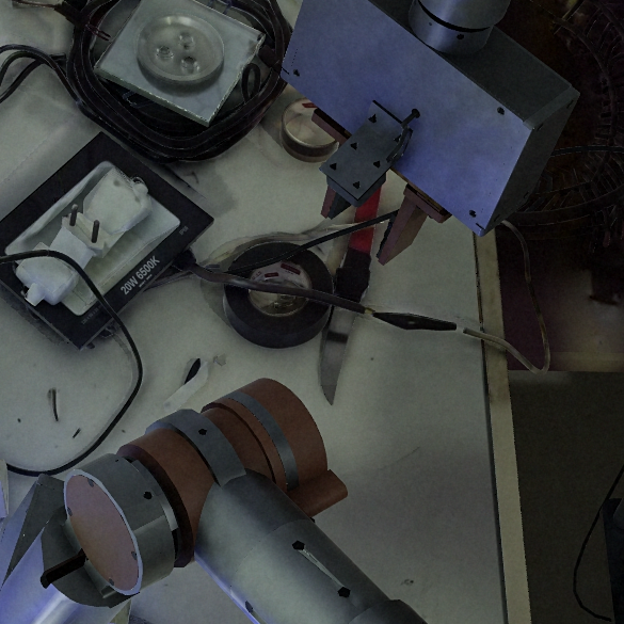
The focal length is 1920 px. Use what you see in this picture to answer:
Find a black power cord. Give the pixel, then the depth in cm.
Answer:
(130, 339), 115.8 cm

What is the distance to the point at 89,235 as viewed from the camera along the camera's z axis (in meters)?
1.155

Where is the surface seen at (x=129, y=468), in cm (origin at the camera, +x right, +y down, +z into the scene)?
(-7.3, 6.2, 76.8)

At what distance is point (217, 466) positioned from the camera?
2.541ft

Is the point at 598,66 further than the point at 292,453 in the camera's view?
Yes

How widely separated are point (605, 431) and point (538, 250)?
0.516 metres

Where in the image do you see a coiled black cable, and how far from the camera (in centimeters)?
[107,96], 124.3 centimeters

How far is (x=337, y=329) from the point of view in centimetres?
118.8

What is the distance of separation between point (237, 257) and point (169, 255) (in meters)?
0.044

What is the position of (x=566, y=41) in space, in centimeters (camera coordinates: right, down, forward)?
(22.3, -23.7, 166.9)

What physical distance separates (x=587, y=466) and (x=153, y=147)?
35.32 inches

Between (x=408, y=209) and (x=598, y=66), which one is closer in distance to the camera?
(x=408, y=209)

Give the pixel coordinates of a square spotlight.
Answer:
(194, 82)

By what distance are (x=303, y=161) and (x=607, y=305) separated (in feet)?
1.255

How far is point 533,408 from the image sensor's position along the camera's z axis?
2028 mm

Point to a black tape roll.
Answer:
[268,333]

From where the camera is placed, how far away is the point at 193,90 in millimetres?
1248

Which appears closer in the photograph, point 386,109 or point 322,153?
point 386,109

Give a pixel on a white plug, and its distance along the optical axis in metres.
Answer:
(120, 206), 1.168 metres

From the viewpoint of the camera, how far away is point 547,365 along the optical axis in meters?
1.271

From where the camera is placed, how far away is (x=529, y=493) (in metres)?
1.976

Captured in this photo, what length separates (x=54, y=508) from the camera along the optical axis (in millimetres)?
926
